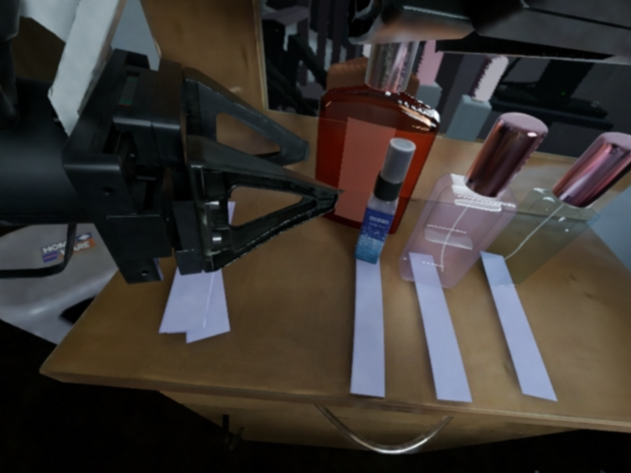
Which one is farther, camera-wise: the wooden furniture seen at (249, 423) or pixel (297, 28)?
wooden furniture seen at (249, 423)

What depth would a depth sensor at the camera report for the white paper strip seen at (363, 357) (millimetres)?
128

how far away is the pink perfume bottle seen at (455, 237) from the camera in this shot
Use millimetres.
130

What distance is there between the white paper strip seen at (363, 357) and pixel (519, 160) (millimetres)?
116

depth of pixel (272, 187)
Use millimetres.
116

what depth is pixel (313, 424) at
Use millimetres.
295

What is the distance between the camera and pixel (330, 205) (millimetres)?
150

